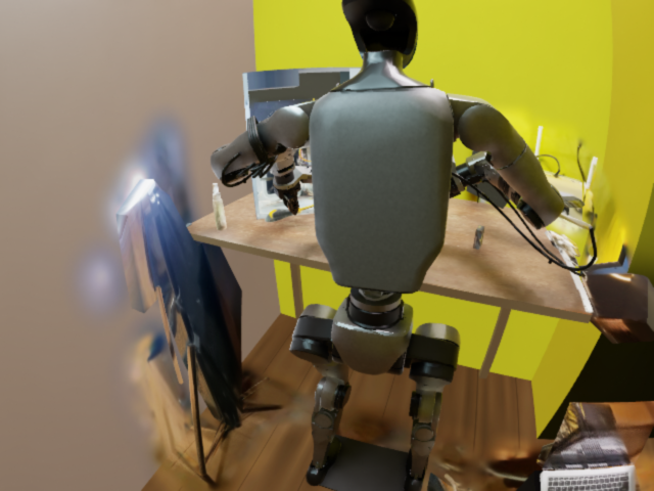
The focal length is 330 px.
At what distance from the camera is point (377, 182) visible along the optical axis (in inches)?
16.68

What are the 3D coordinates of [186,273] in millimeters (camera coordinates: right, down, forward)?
(-368, 74, 813)

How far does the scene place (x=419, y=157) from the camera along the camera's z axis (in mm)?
397

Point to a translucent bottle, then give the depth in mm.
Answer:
(219, 212), 851 mm

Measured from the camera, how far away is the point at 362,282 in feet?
1.55

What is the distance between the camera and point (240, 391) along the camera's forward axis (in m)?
1.13

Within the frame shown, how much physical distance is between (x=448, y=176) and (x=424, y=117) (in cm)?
8.2

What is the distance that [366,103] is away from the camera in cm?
40.7

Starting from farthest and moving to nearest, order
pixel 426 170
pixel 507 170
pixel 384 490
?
1. pixel 384 490
2. pixel 507 170
3. pixel 426 170

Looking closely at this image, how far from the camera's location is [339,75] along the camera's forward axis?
0.95m

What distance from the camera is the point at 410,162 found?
0.40 meters

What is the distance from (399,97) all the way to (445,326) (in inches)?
15.77

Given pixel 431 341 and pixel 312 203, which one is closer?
pixel 431 341

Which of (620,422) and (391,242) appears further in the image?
(620,422)

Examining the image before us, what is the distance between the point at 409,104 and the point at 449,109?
0.05 meters

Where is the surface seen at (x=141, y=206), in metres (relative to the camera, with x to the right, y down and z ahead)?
(-0.406, -0.086, 0.643)

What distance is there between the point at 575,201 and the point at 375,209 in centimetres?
70.1

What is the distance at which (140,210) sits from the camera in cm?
64.2
